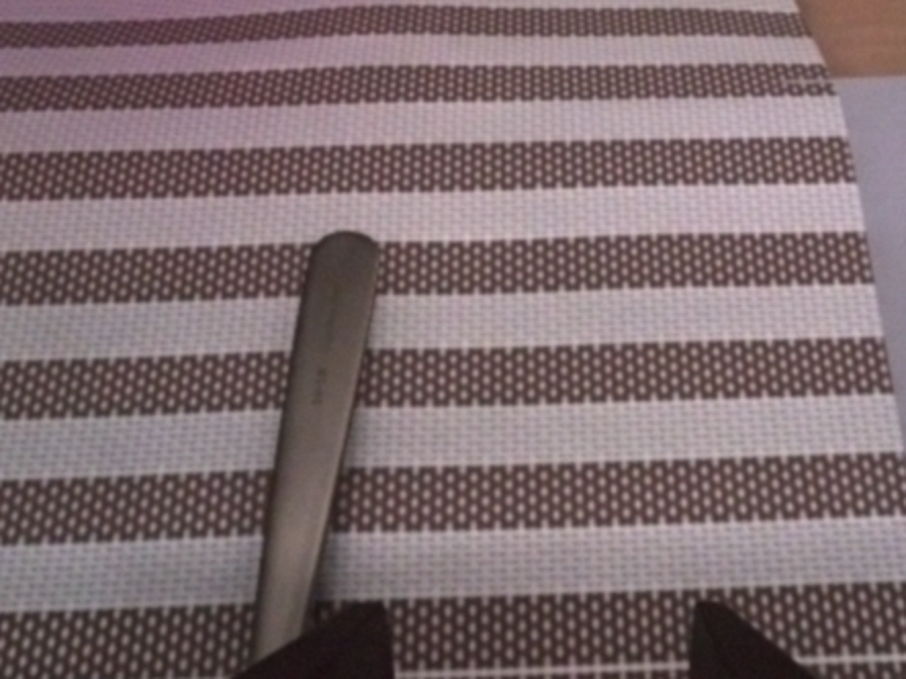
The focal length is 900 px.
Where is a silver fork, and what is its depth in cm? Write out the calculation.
Location: (301, 473)
Opposite edges: (276, 445), (345, 457)
Apparent size = √((345 - 276)² + (457 - 445)²) = 70 px
True size ≈ 1.2 cm
Depth = focal length · true size / apparent size = 900 · 1.2 / 70 = 15.4 cm
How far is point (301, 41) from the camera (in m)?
0.19
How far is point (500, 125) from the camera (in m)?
0.18
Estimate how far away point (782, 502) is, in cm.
15.1
